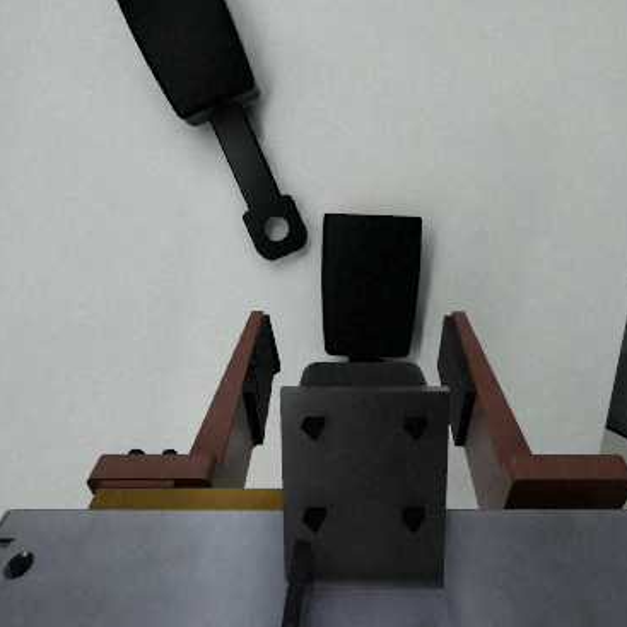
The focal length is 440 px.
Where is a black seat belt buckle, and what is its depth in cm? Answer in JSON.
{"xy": [369, 313], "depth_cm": 21.9}
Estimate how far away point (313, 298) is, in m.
0.248
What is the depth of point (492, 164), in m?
0.247
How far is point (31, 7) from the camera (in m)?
0.248
